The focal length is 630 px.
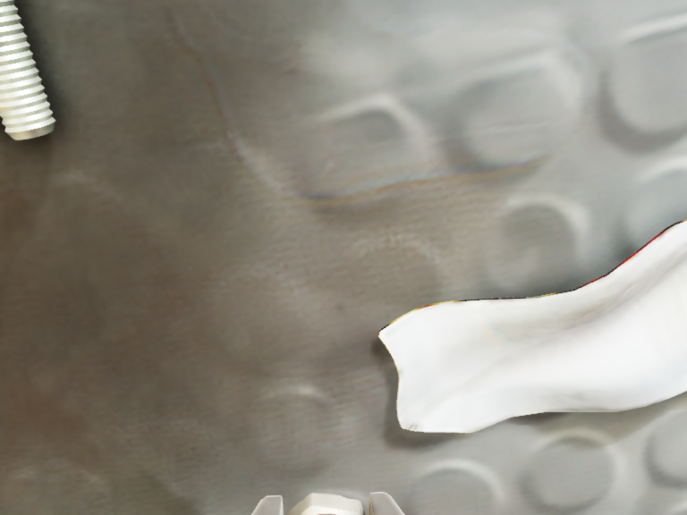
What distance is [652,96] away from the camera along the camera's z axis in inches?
4.65

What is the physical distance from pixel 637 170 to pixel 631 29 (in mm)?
26

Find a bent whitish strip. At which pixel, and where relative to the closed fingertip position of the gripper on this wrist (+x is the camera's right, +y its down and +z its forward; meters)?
(449,360), offset (0.026, -0.022, 0.031)

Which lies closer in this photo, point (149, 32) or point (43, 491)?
point (149, 32)

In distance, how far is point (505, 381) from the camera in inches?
5.39

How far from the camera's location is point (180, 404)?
13.8 centimetres

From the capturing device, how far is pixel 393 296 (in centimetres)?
13.1

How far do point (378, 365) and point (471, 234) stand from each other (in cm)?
3.5

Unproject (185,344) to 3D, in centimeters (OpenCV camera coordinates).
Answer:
(-3.3, 1.8, 13.3)

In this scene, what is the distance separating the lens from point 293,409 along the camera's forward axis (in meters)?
0.140

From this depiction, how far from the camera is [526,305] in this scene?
0.417ft

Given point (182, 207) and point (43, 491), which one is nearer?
point (182, 207)

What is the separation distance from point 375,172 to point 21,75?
0.207 ft

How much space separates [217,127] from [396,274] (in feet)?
0.149

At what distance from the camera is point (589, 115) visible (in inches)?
4.69

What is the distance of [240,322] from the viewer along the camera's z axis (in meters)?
0.132

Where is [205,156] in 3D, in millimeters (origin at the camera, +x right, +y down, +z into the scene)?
(-26, -19, 119)
